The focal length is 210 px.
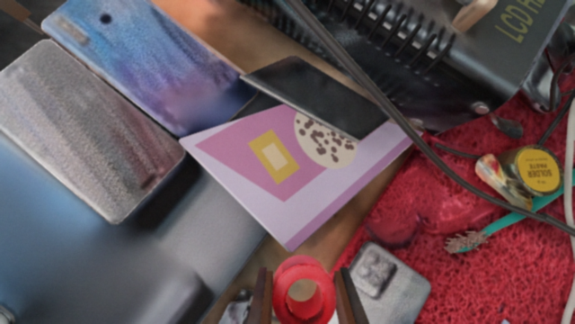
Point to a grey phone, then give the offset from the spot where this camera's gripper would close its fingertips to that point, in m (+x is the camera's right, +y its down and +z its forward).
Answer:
[84, 108], offset (-0.179, -0.105, 0.069)

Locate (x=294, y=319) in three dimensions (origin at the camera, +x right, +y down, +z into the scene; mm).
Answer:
(3, 73, 96)

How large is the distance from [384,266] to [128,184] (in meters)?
0.232

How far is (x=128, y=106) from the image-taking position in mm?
177

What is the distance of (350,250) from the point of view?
0.192 meters

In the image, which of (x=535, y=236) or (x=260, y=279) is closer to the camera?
(x=260, y=279)

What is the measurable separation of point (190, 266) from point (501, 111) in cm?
33.9

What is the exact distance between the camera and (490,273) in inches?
7.70

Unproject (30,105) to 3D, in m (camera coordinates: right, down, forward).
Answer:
(-0.214, -0.047, 0.173)

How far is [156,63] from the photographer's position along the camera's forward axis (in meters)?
0.184

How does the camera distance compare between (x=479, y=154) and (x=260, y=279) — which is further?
(x=479, y=154)

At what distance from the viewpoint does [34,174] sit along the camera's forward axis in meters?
0.168

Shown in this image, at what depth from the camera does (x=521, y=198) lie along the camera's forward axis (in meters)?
0.198

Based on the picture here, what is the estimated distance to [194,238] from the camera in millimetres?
166

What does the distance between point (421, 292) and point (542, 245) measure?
13.3cm

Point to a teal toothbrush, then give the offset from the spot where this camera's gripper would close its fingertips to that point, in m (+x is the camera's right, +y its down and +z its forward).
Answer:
(463, 242), offset (0.152, 0.013, 0.084)

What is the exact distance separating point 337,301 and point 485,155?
21.5cm

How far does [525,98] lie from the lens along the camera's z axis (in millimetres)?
219

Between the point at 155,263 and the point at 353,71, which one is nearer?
the point at 353,71

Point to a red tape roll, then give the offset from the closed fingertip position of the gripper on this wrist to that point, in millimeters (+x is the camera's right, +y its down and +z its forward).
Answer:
(323, 294), offset (9, 2, -7)
